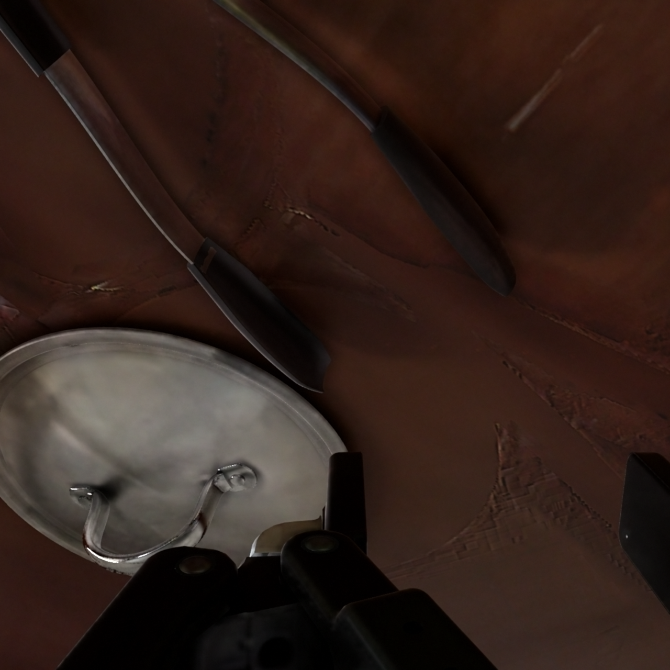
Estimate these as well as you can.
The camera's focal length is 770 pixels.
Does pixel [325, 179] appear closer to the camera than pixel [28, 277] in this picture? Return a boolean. True
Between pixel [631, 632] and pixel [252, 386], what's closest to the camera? Pixel [252, 386]
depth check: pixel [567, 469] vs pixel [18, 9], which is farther Pixel [567, 469]
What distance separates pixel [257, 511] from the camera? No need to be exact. 38 cm
